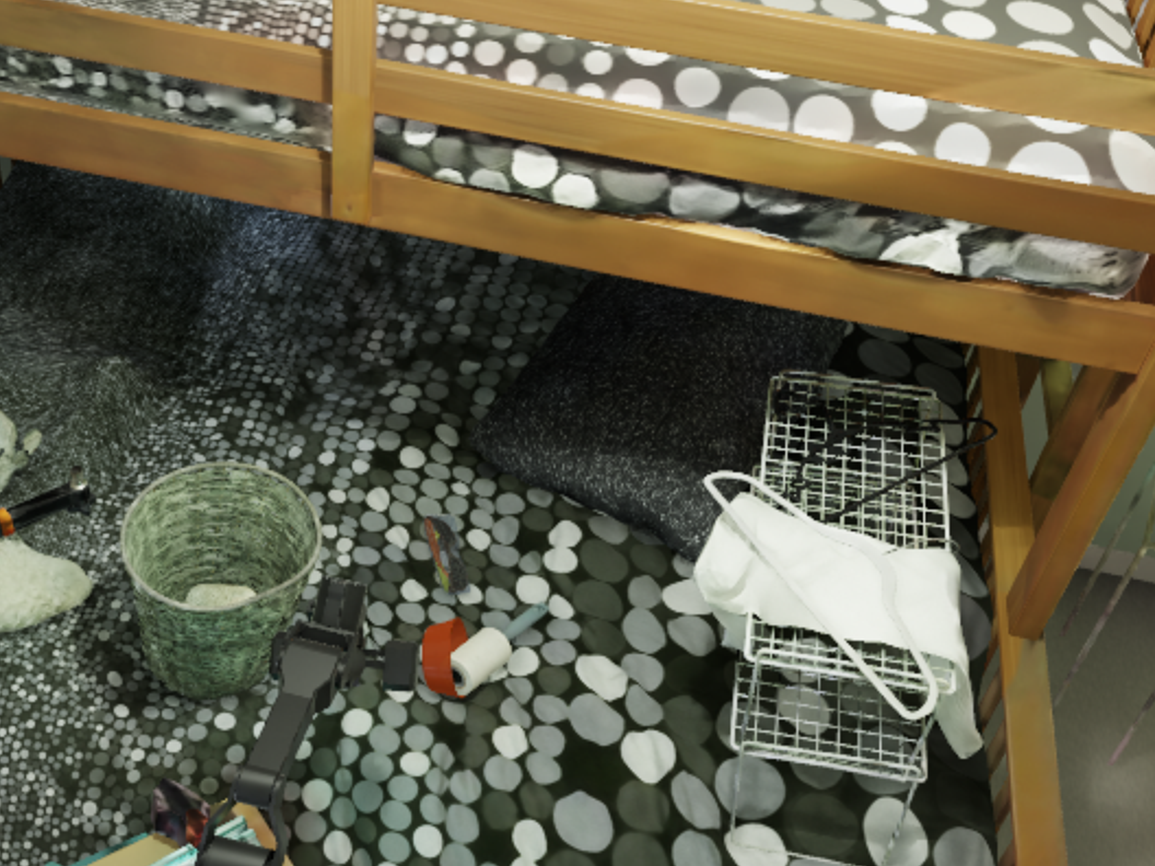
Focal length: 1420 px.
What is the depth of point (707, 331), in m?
2.50
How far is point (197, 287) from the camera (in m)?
2.79
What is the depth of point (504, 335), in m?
2.74
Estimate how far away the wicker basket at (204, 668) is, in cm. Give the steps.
Physical span ≈ 33.5 cm
Edges: (203, 463), (254, 686)
Span in pixels = sqrt((254 - 203)^2 + (686 - 463)^2) = 229 px
Depth = focal length * physical span / span in pixels = 1420 * 33.5 / 229 = 207.7 cm
